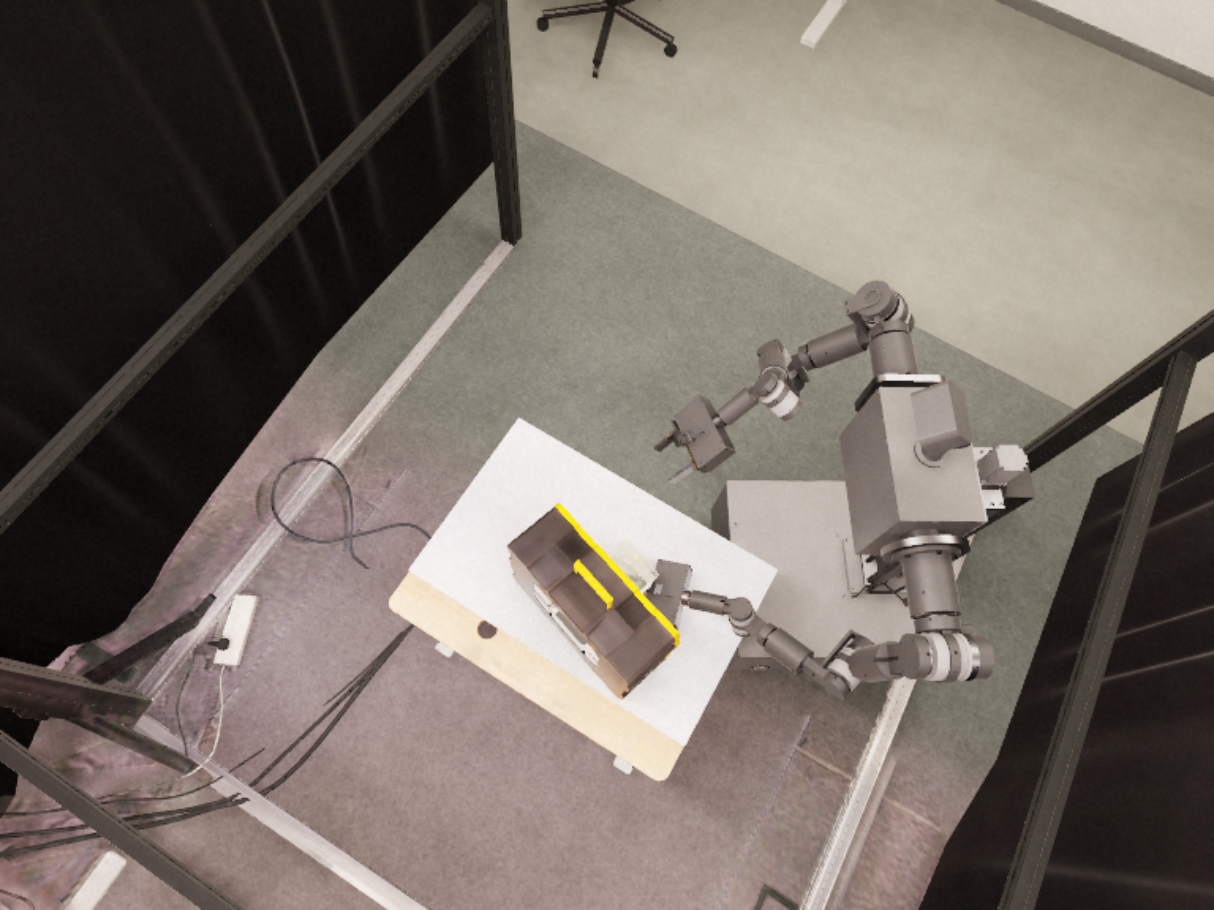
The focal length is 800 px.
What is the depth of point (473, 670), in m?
2.535
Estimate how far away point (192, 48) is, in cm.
171.5
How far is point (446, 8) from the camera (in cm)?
250.6
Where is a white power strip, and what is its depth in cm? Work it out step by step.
Position in the image: (226, 650)
Edges: (220, 664), (241, 595)
Span in the image = √((241 - 220)² + (664 - 595)²) = 72 px
Physical span ≈ 21.6 cm
Distance = focal length · physical span / span in the image = 800 · 21.6 / 72 = 240.0 cm
